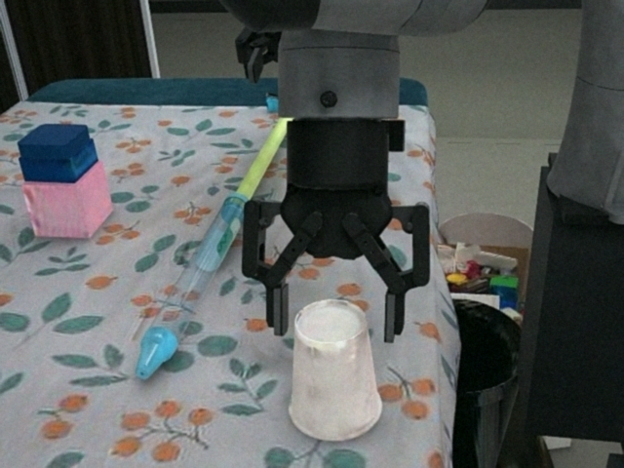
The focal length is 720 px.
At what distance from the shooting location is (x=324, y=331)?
535mm

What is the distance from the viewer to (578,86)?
31.97 inches

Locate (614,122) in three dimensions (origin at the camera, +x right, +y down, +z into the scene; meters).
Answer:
(0.332, -0.122, 0.786)

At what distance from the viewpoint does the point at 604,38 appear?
757 millimetres

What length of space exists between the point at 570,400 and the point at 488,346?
42.4cm

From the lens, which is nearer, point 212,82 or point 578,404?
point 578,404

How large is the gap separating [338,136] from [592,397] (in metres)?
0.655

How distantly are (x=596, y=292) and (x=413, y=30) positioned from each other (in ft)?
1.858

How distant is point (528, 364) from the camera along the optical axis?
3.258 ft

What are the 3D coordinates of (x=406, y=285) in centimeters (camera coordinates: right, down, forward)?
(6.9, 3.8, 52.8)

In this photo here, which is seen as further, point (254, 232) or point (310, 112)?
point (254, 232)

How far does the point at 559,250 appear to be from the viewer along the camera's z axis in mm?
858

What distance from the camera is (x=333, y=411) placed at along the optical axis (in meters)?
0.543

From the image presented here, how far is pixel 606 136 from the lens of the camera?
2.602ft

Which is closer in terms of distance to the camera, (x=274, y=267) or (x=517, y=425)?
(x=274, y=267)

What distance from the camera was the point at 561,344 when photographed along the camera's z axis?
92.6cm

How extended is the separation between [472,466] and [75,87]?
1.011m

